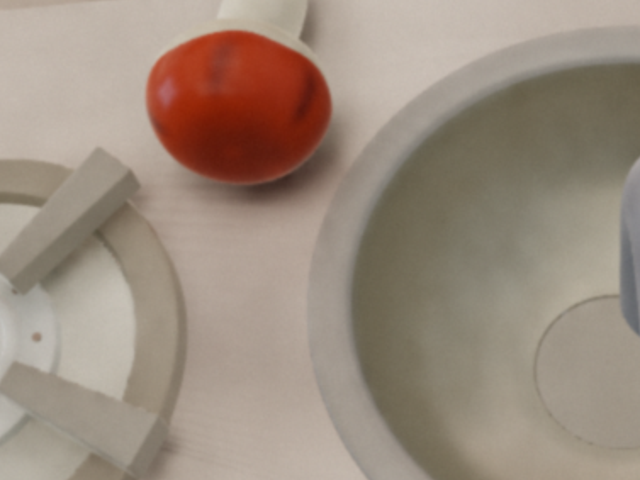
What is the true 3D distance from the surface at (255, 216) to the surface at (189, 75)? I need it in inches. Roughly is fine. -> approx. 2 inches
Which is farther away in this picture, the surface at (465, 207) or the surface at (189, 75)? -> the surface at (465, 207)
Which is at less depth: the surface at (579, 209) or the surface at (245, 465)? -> the surface at (245, 465)
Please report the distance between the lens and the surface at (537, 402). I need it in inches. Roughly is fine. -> approx. 14 inches
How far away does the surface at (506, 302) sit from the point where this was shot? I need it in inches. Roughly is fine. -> approx. 15 inches
